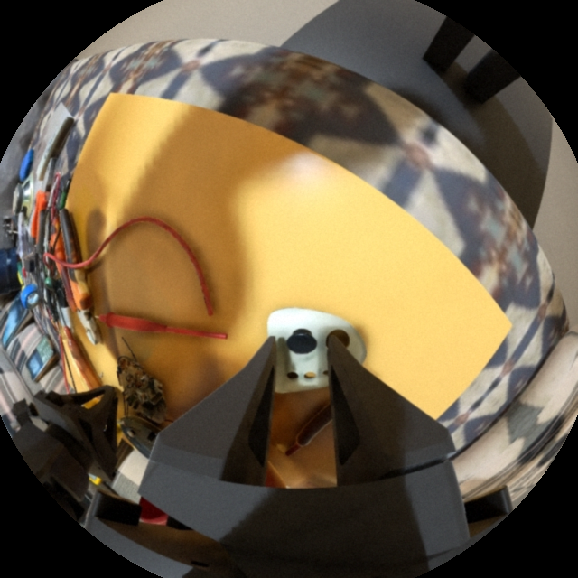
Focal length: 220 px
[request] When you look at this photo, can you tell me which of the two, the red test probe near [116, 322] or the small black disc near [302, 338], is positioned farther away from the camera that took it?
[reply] red test probe
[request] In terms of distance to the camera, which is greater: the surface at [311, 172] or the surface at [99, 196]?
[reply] surface at [99, 196]
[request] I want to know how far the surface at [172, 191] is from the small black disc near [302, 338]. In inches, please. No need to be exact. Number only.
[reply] 5
